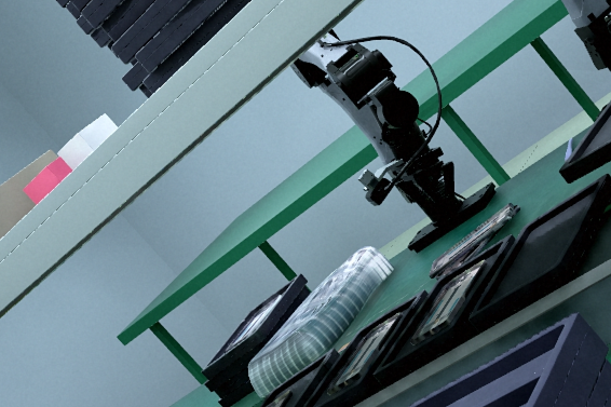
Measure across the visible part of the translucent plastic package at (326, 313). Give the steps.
Physical size ≈ 35.0 cm
Edges: (256, 393), (381, 253)
Apparent size = √((381 - 256)² + (393 - 253)²) = 188 px
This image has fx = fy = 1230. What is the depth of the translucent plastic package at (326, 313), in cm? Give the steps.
Depth = focal length · physical size / apparent size = 1230 · 35.0 / 188 = 229.0 cm
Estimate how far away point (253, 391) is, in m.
2.307
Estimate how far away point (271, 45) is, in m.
1.028
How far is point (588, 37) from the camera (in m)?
1.932
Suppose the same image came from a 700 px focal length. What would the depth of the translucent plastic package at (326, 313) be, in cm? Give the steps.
Depth = focal length · physical size / apparent size = 700 · 35.0 / 188 = 130.3 cm
